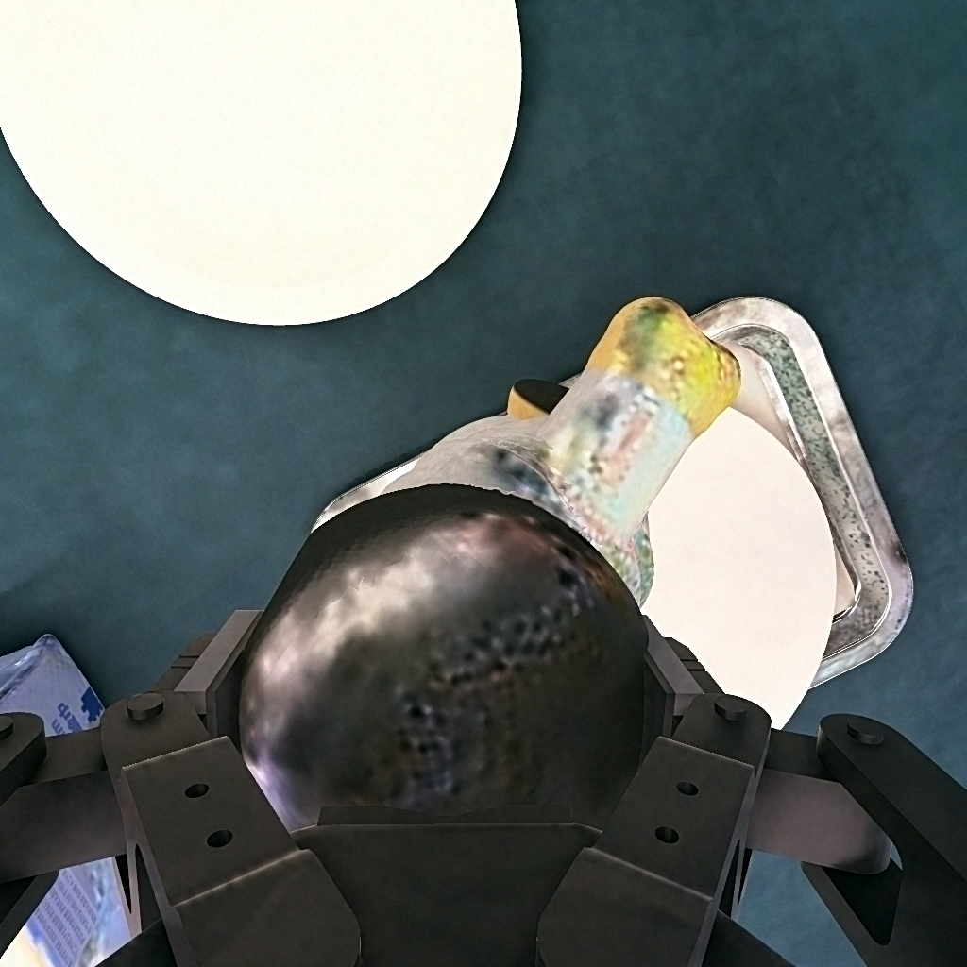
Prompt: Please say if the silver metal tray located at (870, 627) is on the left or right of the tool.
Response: right

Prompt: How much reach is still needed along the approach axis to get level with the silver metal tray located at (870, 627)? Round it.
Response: 16 centimetres

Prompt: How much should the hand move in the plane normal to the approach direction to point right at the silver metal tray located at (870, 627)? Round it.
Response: right by 21 centimetres, down by 7 centimetres

